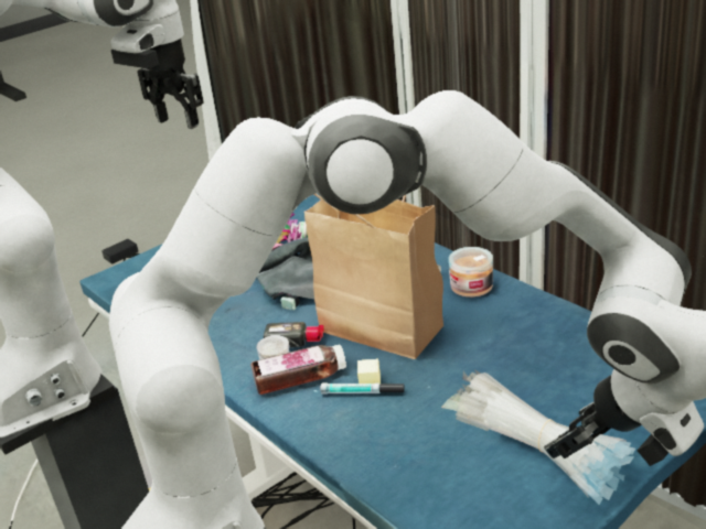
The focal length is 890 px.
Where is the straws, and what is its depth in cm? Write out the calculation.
Position in the image: (501, 417)
Opposite edges: (467, 385), (624, 479)
Span in the image = √((624 - 467)² + (479 - 385)²) = 183 px
Real span ≈ 26.4 cm
Depth = focal length × real span / span in the image = 890 × 26.4 / 183 = 128.4 cm
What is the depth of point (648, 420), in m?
1.114
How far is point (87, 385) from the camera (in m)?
1.528
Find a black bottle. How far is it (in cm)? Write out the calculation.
Position in the image: (298, 331)
Opposite edges: (263, 334), (306, 334)
Span in the image = 306 - 263 = 43 px
Real span ≈ 7.6 cm
Depth = focal length × real span / span in the image = 890 × 7.6 / 43 = 157.3 cm
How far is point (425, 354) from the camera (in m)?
1.562
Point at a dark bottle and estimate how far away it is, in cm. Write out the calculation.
Position in the image: (264, 376)
Opposite edges: (253, 379), (336, 357)
Span in the image = √((336 - 253)² + (379 - 357)²) = 86 px
Real span ≈ 14.4 cm
Depth = focal length × real span / span in the image = 890 × 14.4 / 86 = 149.0 cm
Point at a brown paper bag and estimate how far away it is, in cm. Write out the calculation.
Position in the image: (365, 298)
Opposite edges: (313, 276), (442, 276)
Span in the image = 442 - 313 = 129 px
Real span ≈ 22.8 cm
Depth = focal length × real span / span in the image = 890 × 22.8 / 129 = 157.3 cm
